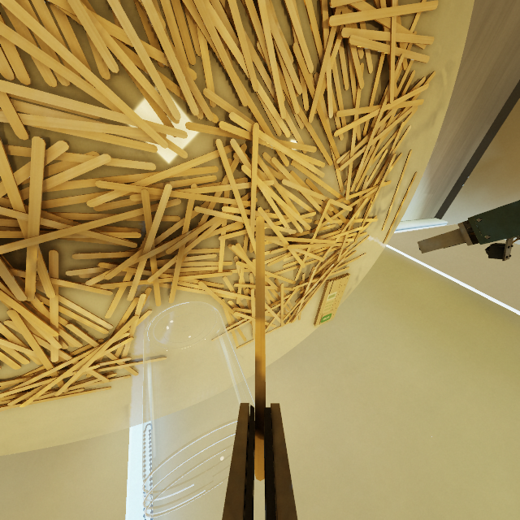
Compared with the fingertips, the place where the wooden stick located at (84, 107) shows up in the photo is higher.
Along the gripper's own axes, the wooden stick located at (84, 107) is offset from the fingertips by 115 millimetres left, 156 millimetres up and 90 millimetres forward.
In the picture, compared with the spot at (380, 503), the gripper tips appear higher.
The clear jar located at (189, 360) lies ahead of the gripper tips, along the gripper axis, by 81 millimetres.
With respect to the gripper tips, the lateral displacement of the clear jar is 68 millimetres left.
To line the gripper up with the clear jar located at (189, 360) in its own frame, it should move 68 millimetres left and 49 millimetres down.
